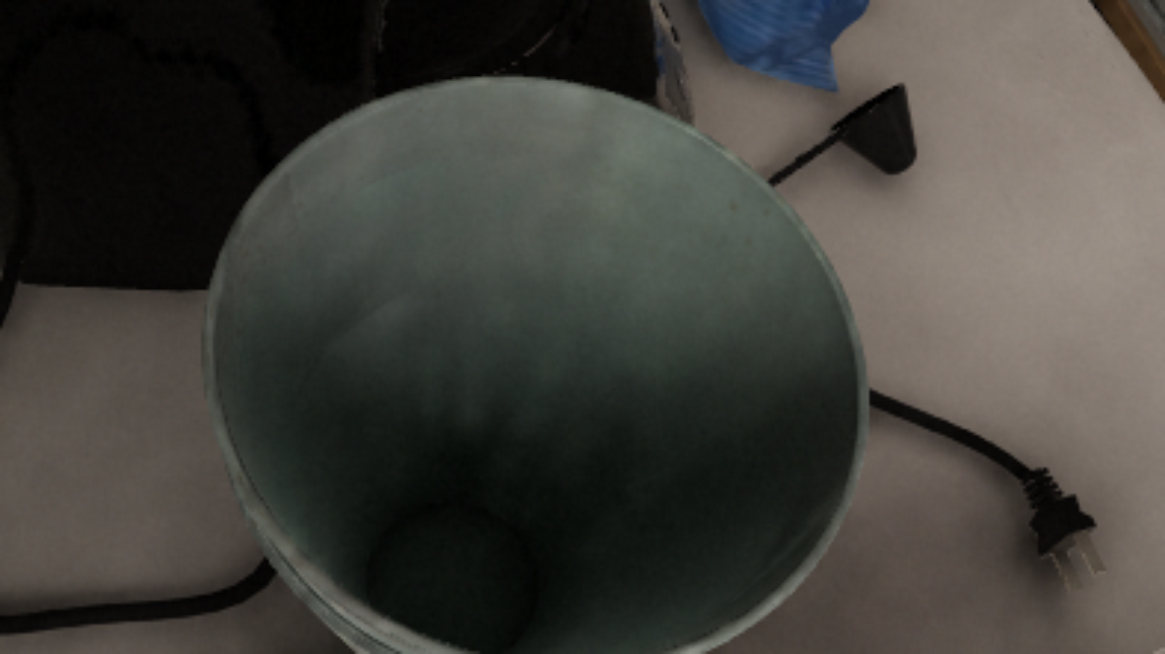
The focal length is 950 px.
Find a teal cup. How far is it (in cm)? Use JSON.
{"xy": [406, 309], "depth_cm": 17.6}
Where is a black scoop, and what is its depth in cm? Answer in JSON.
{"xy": [879, 128], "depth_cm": 33.6}
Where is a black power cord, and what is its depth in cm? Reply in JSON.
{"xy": [190, 605], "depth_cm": 22.5}
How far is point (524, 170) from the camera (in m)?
0.155
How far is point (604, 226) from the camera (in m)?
0.163
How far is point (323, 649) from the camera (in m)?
0.231
